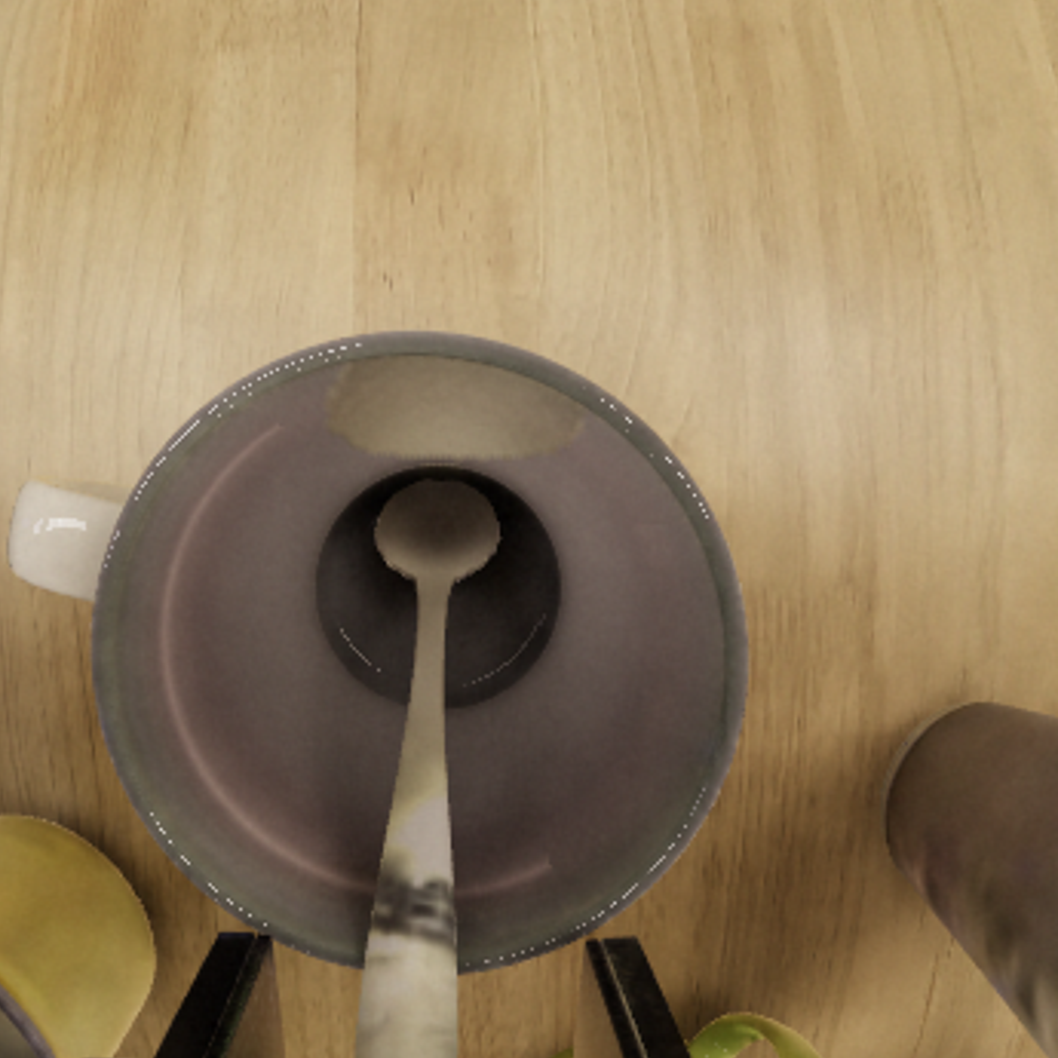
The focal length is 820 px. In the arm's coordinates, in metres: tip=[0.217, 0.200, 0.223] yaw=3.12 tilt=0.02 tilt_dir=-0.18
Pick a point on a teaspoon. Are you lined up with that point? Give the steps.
Teaspoon: pixel (433, 547)
Spot straight below the gripper: (446, 732)
Error right in the picture ≈ -0.003 m
Error up in the picture ≈ 0.054 m
Picture right, in the arm's axes = (cos(yaw), sin(yaw)) = (cos(3.12), sin(3.12)) = (-1.000, 0.022)
Picture up, in the arm's axes = (-sin(yaw), cos(yaw)) = (-0.022, -1.000)
Move = error right × picture right + error up × picture up = -0.003 × (-1.000, 0.022) + 0.054 × (-0.022, -1.000) = (0.002, -0.054) m
Goal = tip + move = (0.217, 0.200) + (0.002, -0.054) = (0.219, 0.146) m
Length of the move = √(0.002² + (-0.054)²) = 0.054 m
Lined up (within 0.02 m)? 0.054 ≥ 0.02, so no
